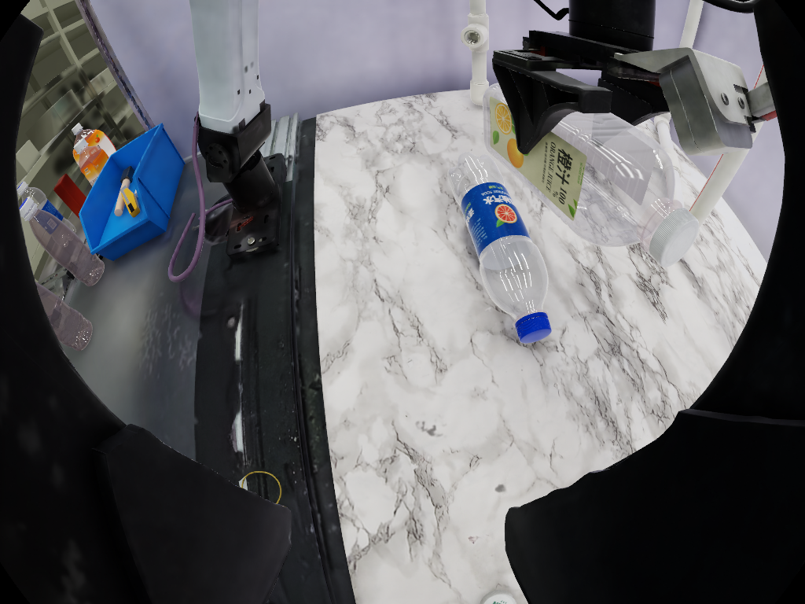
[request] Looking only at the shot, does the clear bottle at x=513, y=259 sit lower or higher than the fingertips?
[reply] higher
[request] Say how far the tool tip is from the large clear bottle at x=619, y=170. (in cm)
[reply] 20.3 centimetres
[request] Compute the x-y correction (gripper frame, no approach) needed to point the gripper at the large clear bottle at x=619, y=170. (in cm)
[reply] 13.0 centimetres right, 13.5 centimetres up
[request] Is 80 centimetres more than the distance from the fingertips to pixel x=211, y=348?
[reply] yes
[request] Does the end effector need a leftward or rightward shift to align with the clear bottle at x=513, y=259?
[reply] right
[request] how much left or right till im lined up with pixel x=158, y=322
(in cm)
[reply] 32.4 centimetres left
